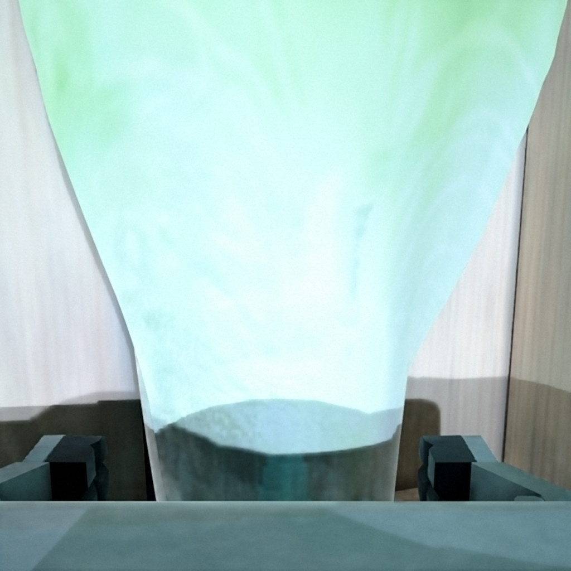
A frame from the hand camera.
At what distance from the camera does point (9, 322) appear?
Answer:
20.1 centimetres
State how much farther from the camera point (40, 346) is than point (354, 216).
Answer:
6.1 centimetres
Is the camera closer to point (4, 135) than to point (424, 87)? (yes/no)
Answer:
no
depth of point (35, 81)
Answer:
19.0 centimetres
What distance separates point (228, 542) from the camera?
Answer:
10.7 centimetres
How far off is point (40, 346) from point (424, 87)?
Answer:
13.4 centimetres
